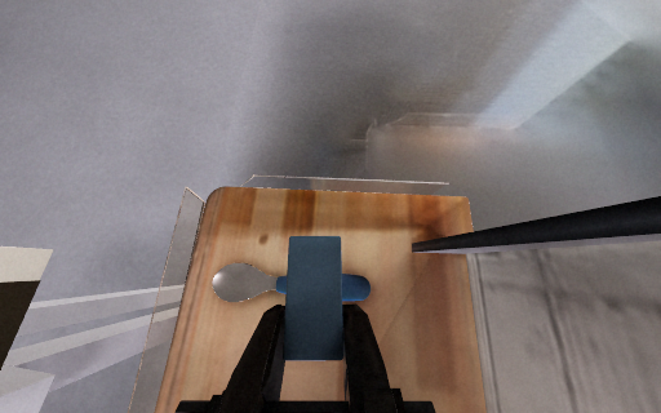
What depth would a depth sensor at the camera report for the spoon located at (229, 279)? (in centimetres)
16.8
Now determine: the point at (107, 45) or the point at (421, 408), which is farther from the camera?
point at (107, 45)
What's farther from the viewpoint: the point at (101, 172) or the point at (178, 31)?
point at (178, 31)
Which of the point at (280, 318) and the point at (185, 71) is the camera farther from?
point at (185, 71)
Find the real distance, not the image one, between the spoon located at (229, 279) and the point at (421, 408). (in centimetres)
15.4
